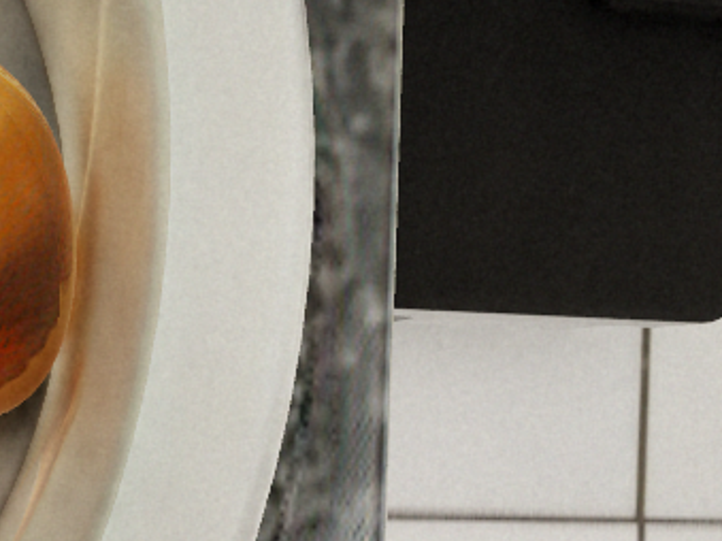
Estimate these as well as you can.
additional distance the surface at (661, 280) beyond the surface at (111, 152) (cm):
57.5
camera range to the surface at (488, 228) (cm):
72.9
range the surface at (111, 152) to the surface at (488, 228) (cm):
56.7
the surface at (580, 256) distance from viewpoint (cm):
73.7
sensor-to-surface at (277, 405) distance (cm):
13.5
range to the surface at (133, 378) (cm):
13.7
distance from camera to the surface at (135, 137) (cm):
15.2
